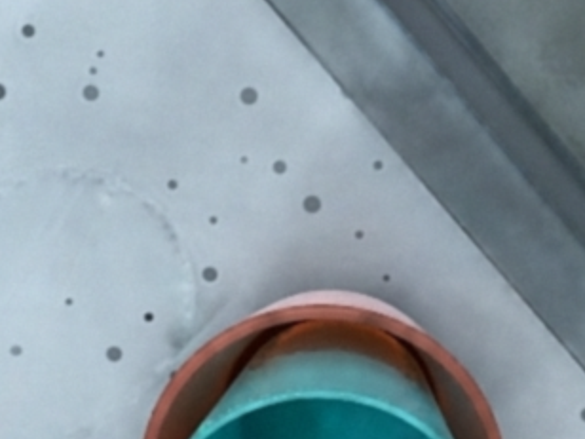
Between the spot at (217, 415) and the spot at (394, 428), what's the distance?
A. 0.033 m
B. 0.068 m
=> B
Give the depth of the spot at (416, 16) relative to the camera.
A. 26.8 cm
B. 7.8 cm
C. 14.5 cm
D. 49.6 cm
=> A
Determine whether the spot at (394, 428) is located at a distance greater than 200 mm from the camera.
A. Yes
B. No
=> A
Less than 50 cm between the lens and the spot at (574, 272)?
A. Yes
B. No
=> A
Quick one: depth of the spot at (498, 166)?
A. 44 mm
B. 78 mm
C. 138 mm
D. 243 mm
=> D
